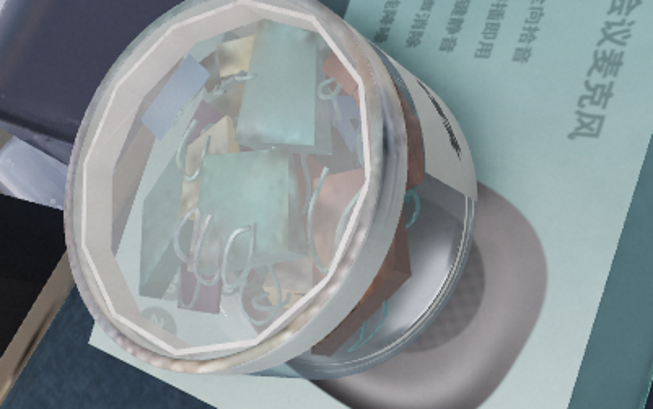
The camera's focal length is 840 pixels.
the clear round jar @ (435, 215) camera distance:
21.8 centimetres.
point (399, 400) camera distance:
24.8 centimetres.
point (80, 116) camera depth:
59.4 centimetres.
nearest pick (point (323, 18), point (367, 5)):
Point (323, 18).
